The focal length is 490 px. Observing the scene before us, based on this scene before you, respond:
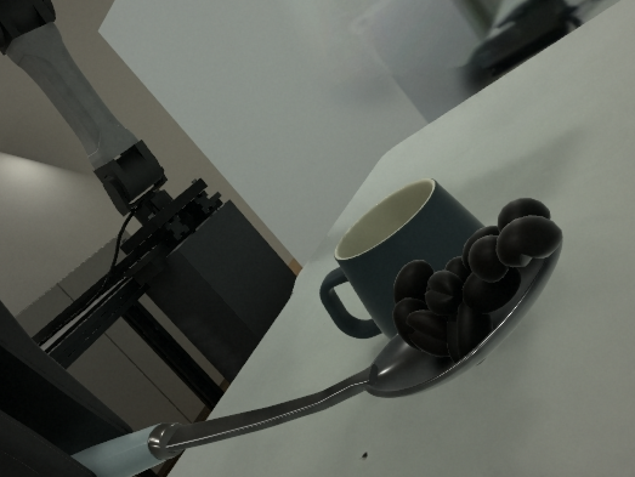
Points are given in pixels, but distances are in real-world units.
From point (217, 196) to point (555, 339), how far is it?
62.2cm

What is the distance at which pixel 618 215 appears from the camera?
1.031 ft

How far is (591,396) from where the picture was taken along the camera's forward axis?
0.739 feet

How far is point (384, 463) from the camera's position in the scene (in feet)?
0.907

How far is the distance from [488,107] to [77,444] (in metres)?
0.704

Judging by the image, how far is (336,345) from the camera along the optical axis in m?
0.430

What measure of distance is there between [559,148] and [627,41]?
8.12 inches

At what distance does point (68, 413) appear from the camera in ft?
0.430

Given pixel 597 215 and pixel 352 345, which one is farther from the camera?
pixel 352 345

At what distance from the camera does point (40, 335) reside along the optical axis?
1094mm

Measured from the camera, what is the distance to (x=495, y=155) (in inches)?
21.24

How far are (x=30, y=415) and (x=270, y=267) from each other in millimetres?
640

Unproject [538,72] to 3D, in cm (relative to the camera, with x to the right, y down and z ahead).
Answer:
(29.9, -22.9, 68.9)

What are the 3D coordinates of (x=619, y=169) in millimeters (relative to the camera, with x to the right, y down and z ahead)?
(206, -49, 355)

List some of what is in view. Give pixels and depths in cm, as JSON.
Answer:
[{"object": "spoon", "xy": [153, 449], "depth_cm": 11.1}, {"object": "coffee beans", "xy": [407, 302], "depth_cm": 9.1}]

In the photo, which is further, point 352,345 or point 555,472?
point 352,345

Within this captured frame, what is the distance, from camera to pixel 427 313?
0.087 metres

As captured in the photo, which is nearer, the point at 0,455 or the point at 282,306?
the point at 0,455
